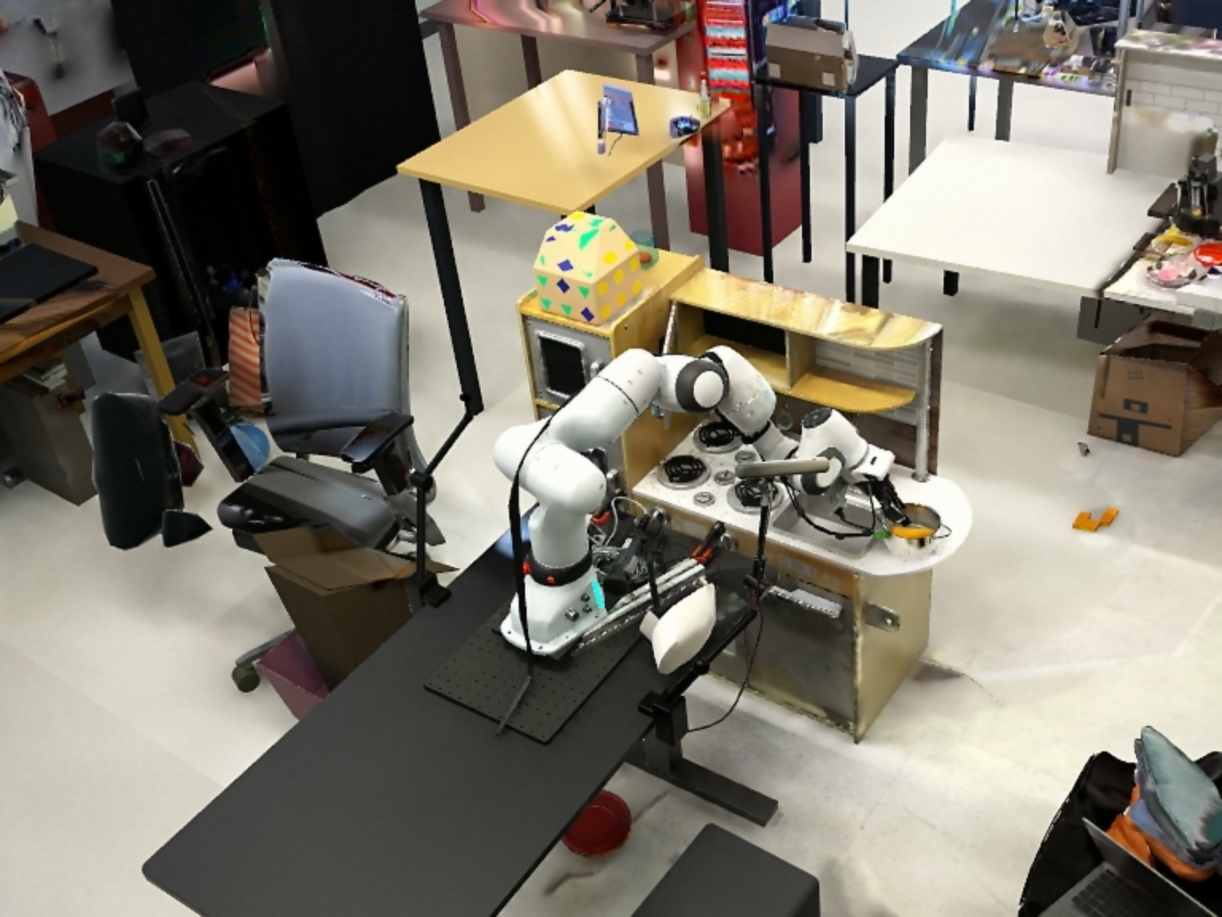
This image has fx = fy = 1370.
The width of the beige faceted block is 25 centimeters.
